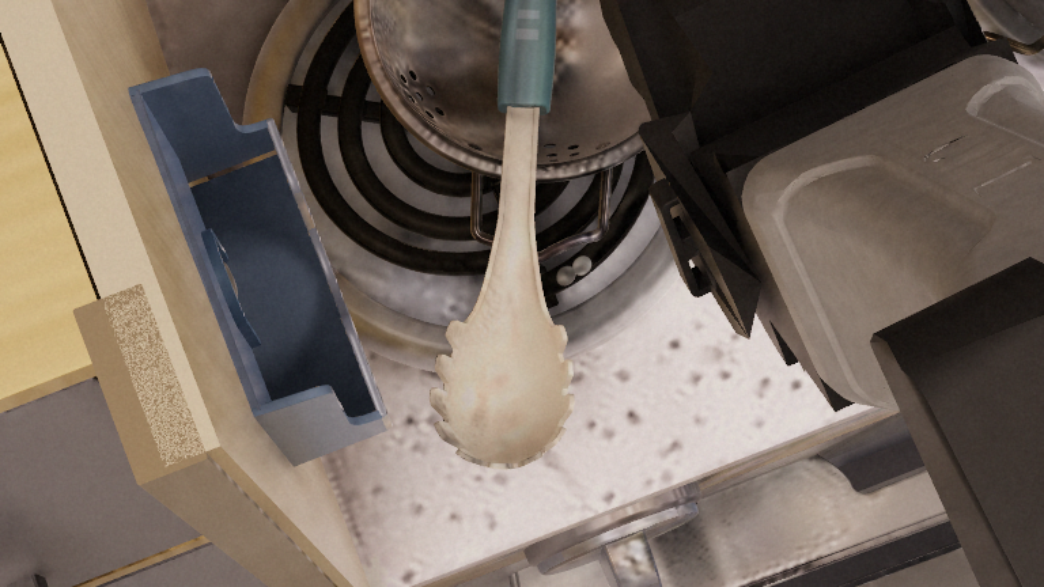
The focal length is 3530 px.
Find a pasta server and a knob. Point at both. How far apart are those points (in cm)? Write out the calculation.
Pasta server: pixel (511, 353), depth ≈ 93.4 cm
Knob: pixel (620, 567), depth ≈ 102.1 cm
Offset in the image plane ≈ 7.1 cm
Depth offset = 102.1 - 93.4 = 8.7 cm
Distance = sqrt(offset in the image plane^2 + depth offset^2) = sqrt(7.1^2 + 8.7^2) = 11.2 cm
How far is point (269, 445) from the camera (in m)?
0.705
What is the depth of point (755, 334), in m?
0.992
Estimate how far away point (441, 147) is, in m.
0.943
